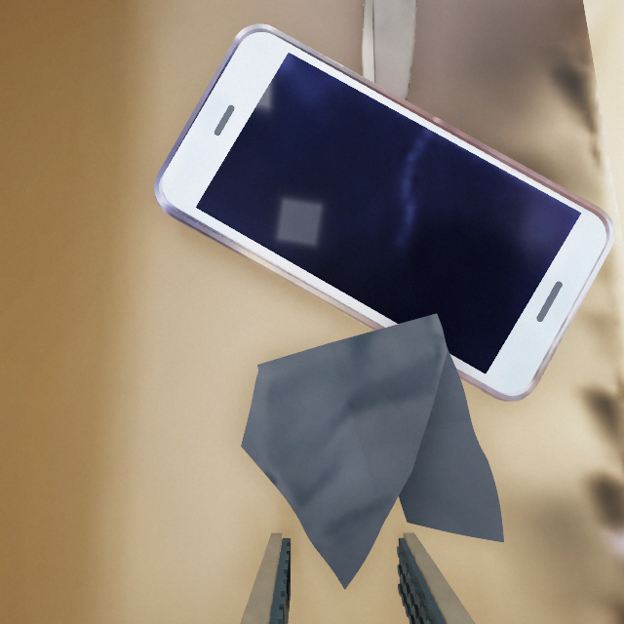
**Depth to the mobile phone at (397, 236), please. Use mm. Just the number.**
112

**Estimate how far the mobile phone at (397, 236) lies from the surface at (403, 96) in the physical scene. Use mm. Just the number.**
65

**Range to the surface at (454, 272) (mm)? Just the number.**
112

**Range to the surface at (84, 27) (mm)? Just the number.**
142

